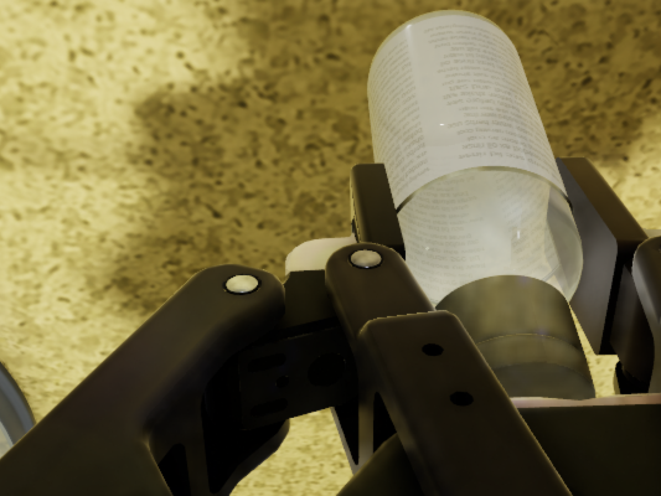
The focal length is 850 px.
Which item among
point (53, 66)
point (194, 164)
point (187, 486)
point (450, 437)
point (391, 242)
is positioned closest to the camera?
point (450, 437)

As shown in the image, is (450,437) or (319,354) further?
(319,354)

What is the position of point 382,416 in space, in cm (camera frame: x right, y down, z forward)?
(0.6, 2.0, 10.3)

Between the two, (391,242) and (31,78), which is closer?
(391,242)

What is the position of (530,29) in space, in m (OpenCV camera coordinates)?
(0.054, -0.059, 0.231)

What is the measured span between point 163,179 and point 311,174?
46mm

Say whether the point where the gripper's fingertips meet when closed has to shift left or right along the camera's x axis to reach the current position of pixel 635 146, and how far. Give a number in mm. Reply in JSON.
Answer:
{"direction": "right", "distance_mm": 66}

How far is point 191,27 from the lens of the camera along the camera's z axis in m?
0.225

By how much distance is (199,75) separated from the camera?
0.235 metres

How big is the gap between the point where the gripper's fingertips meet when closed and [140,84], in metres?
0.110

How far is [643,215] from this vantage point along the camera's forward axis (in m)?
0.280

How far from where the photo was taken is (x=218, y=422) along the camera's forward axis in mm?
124

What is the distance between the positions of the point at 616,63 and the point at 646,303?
14.0cm

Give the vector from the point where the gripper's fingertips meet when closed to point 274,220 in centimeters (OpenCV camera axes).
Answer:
(-4.5, 0.0, 10.3)

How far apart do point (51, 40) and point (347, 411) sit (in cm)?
14.8

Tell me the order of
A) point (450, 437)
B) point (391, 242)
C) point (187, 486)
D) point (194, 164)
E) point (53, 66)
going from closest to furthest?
point (450, 437) → point (187, 486) → point (391, 242) → point (53, 66) → point (194, 164)

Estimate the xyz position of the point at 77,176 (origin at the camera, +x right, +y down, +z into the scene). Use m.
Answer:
(-0.077, -0.022, 0.257)

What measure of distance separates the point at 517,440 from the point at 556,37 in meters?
0.174

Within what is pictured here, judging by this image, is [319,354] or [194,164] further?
[194,164]

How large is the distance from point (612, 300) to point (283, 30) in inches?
4.96

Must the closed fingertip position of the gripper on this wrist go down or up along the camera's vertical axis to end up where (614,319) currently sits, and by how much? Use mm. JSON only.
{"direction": "down", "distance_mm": 20}

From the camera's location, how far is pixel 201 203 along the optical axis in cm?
26.7

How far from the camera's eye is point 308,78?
0.781 feet

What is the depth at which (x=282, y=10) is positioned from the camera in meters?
0.223

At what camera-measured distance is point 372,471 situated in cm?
9.0

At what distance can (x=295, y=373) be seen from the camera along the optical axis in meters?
0.121

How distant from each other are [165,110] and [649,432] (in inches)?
7.09
